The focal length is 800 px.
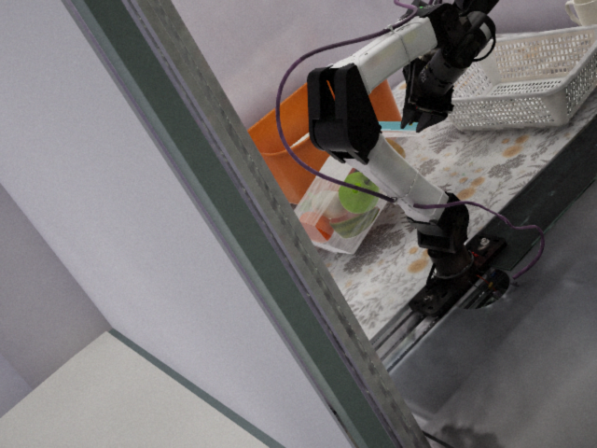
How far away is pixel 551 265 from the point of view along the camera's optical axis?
4.306 feet

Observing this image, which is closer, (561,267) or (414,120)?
(561,267)

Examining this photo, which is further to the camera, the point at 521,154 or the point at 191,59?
the point at 521,154

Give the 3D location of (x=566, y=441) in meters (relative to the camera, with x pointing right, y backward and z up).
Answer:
(0.342, -1.023, -0.277)

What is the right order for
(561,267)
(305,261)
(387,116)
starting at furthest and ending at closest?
(387,116)
(561,267)
(305,261)

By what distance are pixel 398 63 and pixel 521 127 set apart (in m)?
0.57

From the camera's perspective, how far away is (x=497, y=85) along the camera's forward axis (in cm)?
191.6

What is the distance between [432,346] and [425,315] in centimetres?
7.7

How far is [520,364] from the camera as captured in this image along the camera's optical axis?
1167mm

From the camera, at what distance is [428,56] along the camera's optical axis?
1417mm

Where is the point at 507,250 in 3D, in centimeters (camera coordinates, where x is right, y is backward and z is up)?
(36.4, -139.5, -4.6)

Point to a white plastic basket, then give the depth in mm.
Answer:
(558, 113), 1607 mm

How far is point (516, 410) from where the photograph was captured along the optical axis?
110.3 centimetres

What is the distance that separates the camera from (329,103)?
122.7 cm

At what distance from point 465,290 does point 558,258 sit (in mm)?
161

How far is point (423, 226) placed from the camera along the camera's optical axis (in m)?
1.34

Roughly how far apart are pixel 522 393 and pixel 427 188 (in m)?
0.36

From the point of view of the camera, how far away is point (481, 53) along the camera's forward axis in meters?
1.91
